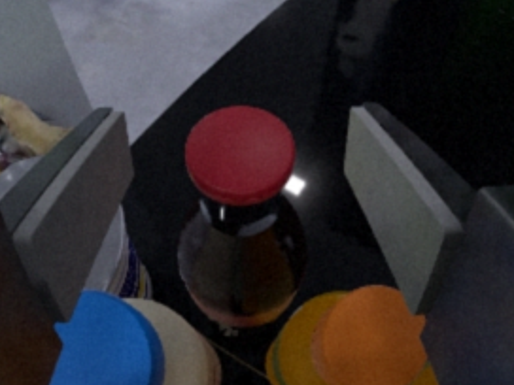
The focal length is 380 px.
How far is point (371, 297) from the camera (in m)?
0.097
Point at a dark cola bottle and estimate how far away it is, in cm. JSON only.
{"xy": [257, 242], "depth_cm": 11.3}
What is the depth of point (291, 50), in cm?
38.4
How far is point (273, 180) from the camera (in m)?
0.087
